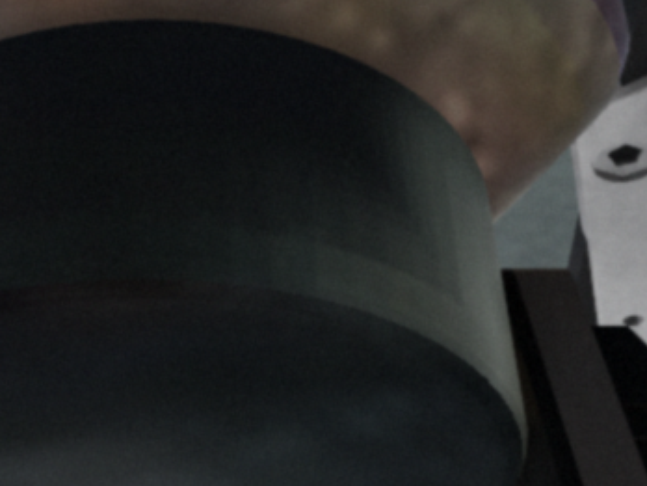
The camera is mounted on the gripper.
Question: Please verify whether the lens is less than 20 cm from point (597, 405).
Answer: yes

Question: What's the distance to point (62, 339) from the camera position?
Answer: around 11.1 cm

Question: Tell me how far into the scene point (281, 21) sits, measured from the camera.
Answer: around 12.4 cm

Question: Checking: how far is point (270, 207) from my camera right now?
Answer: around 11.1 cm

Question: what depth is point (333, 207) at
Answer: around 11.4 cm

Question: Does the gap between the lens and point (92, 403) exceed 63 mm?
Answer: yes

